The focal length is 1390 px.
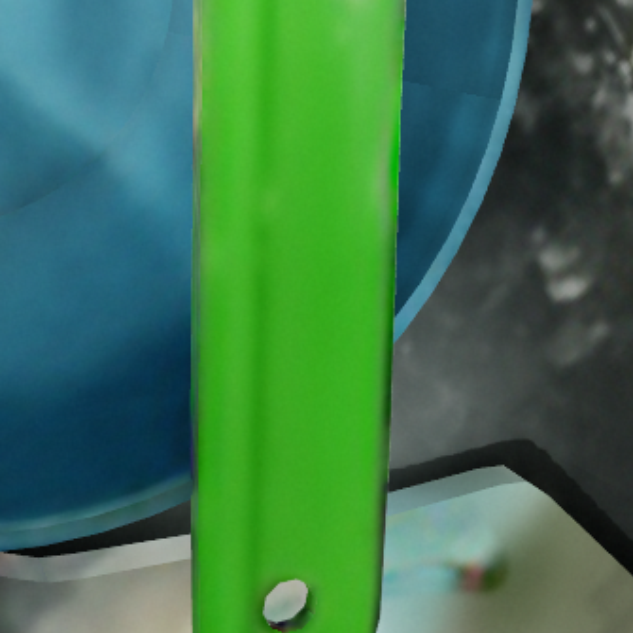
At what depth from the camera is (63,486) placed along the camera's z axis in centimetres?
13.7

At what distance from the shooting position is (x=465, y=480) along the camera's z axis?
222 mm

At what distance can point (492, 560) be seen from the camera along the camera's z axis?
222 mm

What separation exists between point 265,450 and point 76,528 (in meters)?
0.019

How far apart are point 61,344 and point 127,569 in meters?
0.048

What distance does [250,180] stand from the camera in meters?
0.128

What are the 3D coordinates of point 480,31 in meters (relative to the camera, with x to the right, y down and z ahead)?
(0.017, -0.030, 0.142)

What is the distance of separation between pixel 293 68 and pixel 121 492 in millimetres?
44

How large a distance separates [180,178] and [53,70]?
2.4 centimetres

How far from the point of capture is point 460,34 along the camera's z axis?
145 mm

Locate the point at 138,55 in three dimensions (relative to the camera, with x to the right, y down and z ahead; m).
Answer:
(-0.024, -0.035, 0.185)

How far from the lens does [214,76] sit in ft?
0.408

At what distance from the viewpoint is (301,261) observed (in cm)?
13.2

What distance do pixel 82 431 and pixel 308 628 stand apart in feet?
0.101

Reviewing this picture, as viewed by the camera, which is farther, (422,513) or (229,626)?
(422,513)

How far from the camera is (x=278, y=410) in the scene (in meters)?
0.134

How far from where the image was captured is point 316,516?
5.45 inches

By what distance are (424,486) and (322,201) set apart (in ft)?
0.326

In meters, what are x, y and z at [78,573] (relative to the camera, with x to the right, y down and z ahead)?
(-0.033, 0.036, 0.196)
